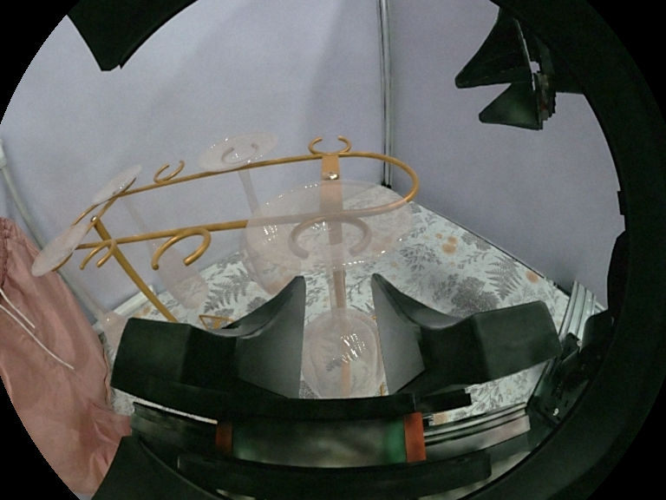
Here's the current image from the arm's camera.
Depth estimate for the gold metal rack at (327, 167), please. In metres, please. Around 0.158 m
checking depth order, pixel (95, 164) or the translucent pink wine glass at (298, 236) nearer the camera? The translucent pink wine glass at (298, 236)
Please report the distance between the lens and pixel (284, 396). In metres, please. Around 0.089 m
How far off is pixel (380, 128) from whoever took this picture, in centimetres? Around 75.5 cm
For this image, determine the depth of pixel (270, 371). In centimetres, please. Around 7.5 cm
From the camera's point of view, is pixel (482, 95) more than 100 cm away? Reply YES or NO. NO
